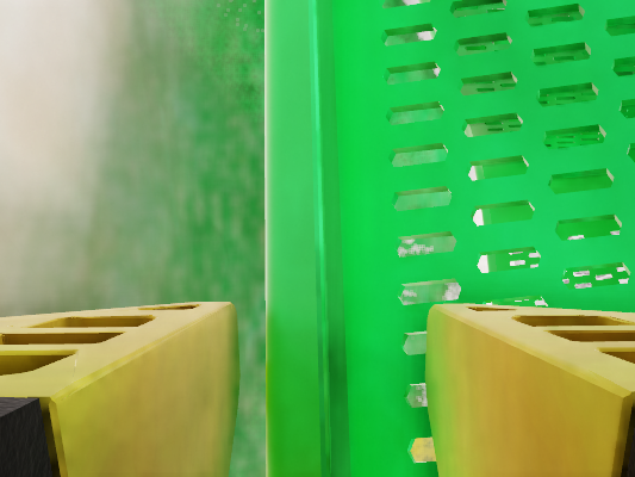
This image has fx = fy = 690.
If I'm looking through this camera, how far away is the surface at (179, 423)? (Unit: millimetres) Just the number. 61
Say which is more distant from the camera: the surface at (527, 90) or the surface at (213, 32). surface at (213, 32)
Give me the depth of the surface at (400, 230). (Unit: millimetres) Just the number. 108
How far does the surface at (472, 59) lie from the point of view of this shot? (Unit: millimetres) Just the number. 115
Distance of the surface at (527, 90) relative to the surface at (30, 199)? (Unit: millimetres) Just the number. 78
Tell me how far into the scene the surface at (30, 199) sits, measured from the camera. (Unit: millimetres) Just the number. 98
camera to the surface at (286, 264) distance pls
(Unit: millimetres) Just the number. 88
